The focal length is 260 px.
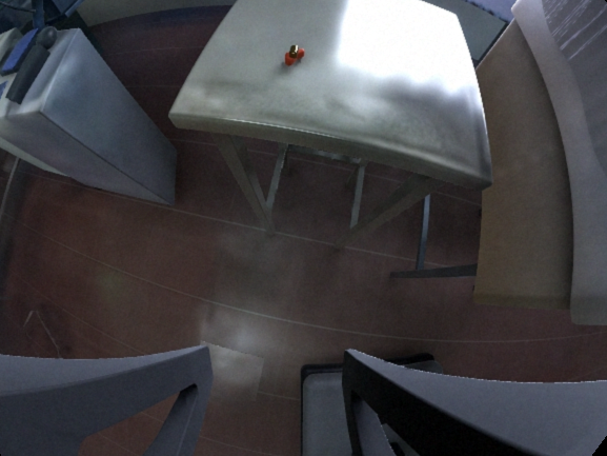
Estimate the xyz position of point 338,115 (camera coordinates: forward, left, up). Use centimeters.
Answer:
(20.2, -2.9, 9.3)

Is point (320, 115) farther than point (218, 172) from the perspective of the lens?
No

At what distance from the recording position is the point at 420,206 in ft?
3.23

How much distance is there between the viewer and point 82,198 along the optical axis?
93.1cm

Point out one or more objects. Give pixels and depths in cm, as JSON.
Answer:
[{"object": "metal stand", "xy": [461, 271], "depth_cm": 48.8}]

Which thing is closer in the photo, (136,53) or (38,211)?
(38,211)

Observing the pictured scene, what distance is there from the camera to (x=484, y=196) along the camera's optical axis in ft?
1.15

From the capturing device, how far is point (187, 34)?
113.5cm

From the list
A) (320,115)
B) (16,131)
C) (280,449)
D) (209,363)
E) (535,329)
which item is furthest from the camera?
(535,329)

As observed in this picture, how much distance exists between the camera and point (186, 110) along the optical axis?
0.651 ft

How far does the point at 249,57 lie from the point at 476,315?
118.6cm

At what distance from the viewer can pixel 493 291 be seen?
0.928 ft

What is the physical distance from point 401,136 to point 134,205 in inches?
42.72

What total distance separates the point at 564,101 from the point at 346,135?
10.92 inches

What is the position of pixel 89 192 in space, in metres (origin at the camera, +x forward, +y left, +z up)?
(0.938, 1.014, 0.161)

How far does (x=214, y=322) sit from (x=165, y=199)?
472 mm

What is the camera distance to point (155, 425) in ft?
2.50

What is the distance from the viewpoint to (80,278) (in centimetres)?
86.3
